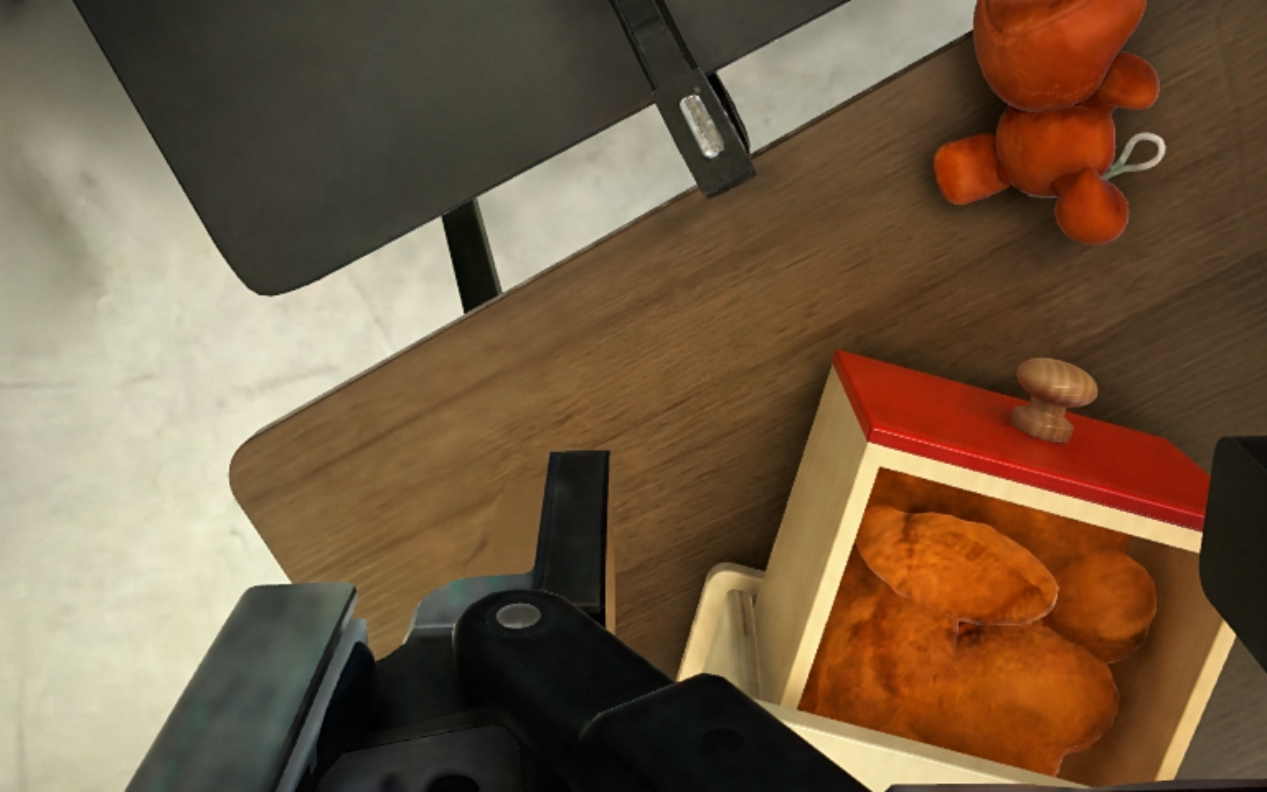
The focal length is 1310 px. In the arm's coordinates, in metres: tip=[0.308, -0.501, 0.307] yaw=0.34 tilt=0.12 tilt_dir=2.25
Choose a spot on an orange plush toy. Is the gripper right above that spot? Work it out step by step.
Orange plush toy: pixel (1033, 40)
Spot straight below the gripper: (775, 218)
Offset right in the picture ≈ 0.071 m
Offset up in the picture ≈ 0.056 m
Picture right, in the arm's axes = (cos(yaw), sin(yaw)) = (cos(0.34), sin(0.34)) = (0.943, 0.333)
Picture up, in the arm's axes = (-sin(yaw), cos(yaw)) = (-0.333, 0.943)
Move = offset right × picture right + offset up × picture up = 0.071 × (0.943, 0.333) + 0.056 × (-0.333, 0.943) = (0.048, 0.076) m
Target = tip + move = (0.308, -0.501) + (0.048, 0.076) = (0.356, -0.425) m
Length of the move = √(0.048² + 0.076²) = 0.090 m
Lined up (within 0.02 m)? 0.090 ≥ 0.02, so no
